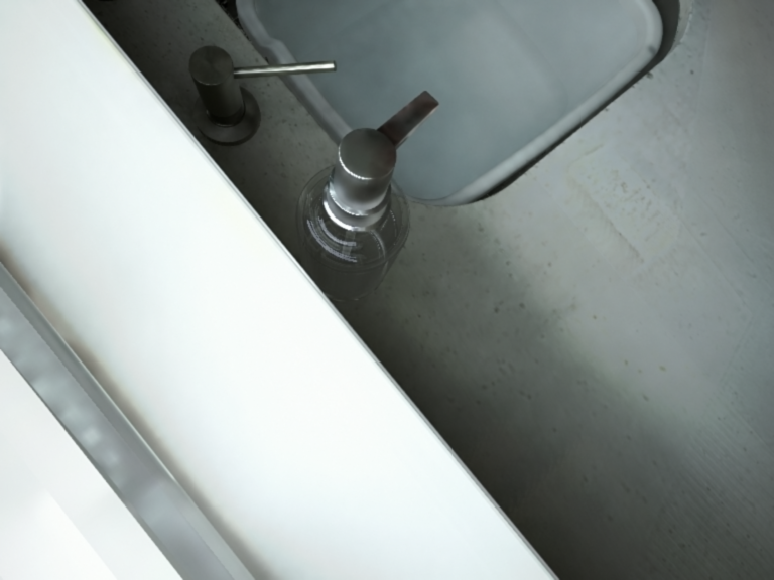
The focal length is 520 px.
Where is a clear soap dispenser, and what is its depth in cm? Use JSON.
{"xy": [339, 249], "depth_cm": 29.7}
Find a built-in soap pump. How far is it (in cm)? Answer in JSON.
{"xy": [209, 75], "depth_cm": 35.8}
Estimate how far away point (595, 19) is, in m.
0.60
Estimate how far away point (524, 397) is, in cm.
42.1
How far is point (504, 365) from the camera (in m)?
0.42
